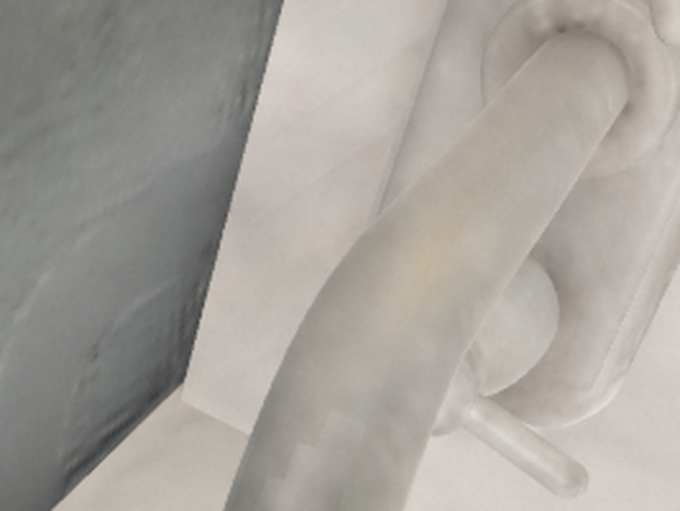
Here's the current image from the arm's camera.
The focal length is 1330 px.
Input: Depth-wise, which is further back, pixel (678, 121) or pixel (256, 364)? Reply in plain English.
Output: The more distant is pixel (256, 364).
Input: What distance is pixel (479, 476) from the camera at? (Unit: m) Reply in plain English.
Output: Estimated at 0.308m.
Input: How much depth separates pixel (331, 389) from pixel (221, 415)? (Unit: m) Reply in plain English.
Output: 0.191m farther.
Input: Could you estimate how far pixel (228, 159) is from the camera? (Unit: m) Reply in plain English.
Output: About 0.299m.
Input: What's the spatial distance between pixel (331, 389) and pixel (228, 159)? (Unit: m) Reply in plain English.
Output: Close to 0.166m.
Input: From the viewpoint of this shot, is pixel (369, 88) under 0.2m away? Write 1 for yes and 0 for no.
Output: 0
